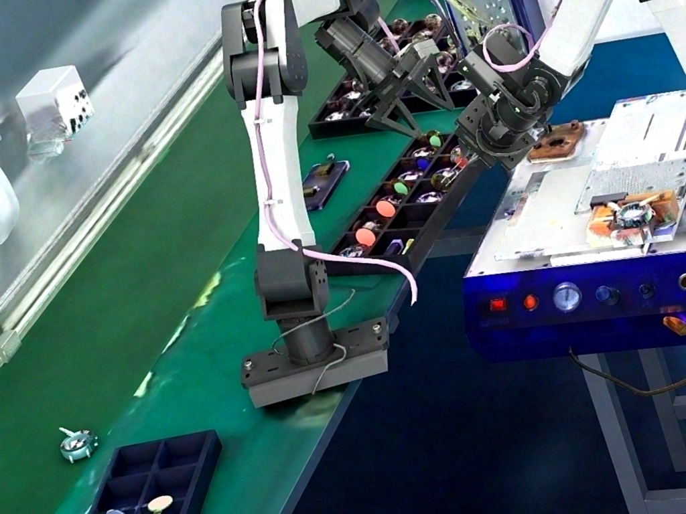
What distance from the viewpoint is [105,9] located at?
3431 millimetres

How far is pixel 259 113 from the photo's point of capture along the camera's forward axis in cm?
256.4

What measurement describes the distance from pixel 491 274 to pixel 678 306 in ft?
0.920

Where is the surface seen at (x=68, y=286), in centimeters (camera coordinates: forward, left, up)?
(313.4, 42.6, -4.5)

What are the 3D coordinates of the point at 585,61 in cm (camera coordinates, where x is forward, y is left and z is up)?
(257.7, -31.0, 25.0)

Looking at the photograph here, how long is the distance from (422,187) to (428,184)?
0.011 metres

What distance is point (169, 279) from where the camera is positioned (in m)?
3.041

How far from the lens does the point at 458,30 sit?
295.9cm

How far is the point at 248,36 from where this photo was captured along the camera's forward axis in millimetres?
2619

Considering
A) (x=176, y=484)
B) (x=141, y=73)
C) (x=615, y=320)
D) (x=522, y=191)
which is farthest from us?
(x=141, y=73)

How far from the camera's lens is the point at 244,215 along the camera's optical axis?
3144 mm

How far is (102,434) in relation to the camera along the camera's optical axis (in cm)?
271.3

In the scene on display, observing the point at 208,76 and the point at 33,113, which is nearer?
the point at 33,113

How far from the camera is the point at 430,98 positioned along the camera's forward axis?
279.4 centimetres

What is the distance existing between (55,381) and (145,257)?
322mm

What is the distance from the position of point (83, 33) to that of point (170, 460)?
1.025 meters

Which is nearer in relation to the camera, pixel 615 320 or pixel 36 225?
pixel 615 320
